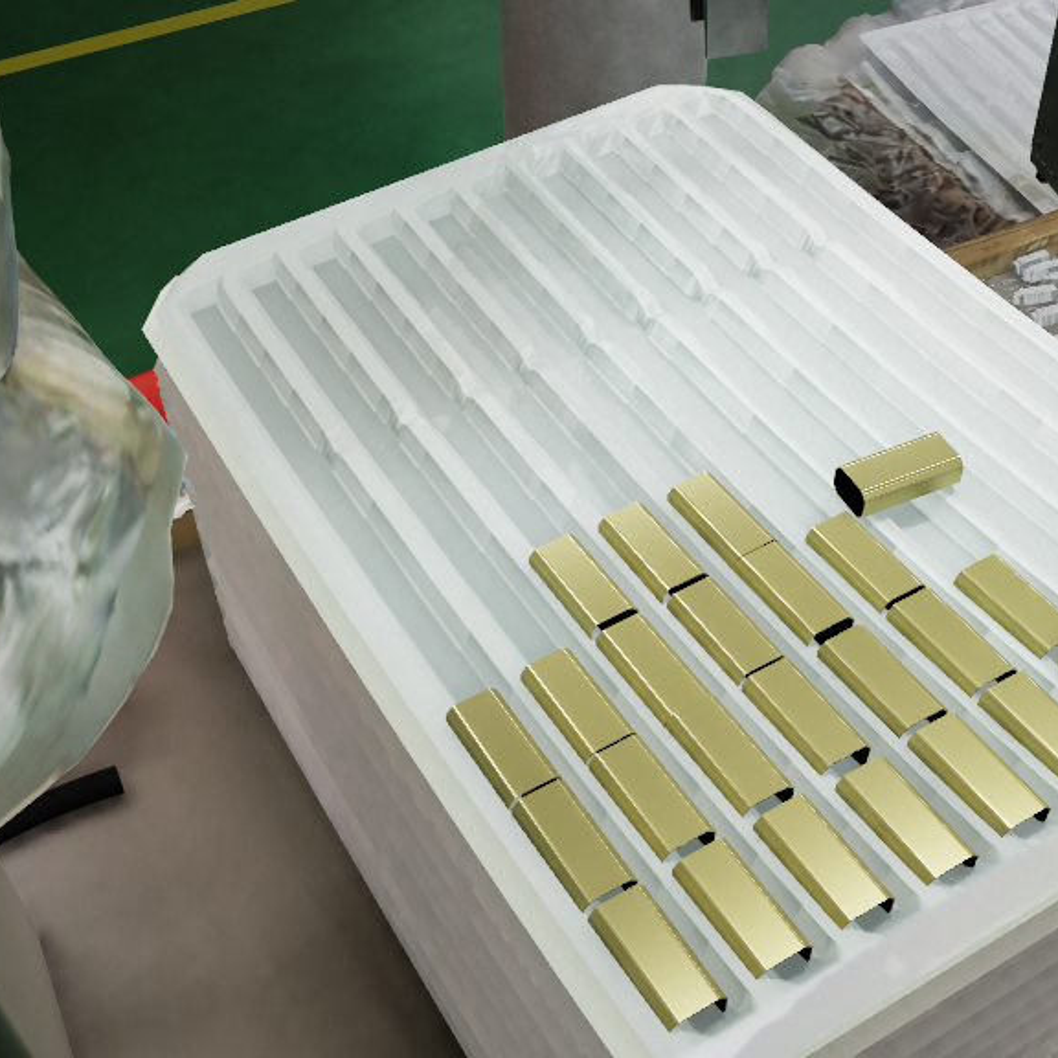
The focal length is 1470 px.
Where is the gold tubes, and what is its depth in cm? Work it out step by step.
Pixel: (884, 783)
Endpoints: (856, 769), (949, 869)
Apparent span = sqrt((949 - 856)^2 + (869 - 769)^2) = 137 px
True span: about 3.8 cm
Depth = focal length * true span / apparent span = 1470 * 3.8 / 137 = 40.8 cm
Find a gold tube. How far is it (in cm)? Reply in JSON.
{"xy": [744, 537], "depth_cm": 50.2}
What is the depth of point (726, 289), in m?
0.599
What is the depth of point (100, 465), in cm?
45.3
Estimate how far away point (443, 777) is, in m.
0.467
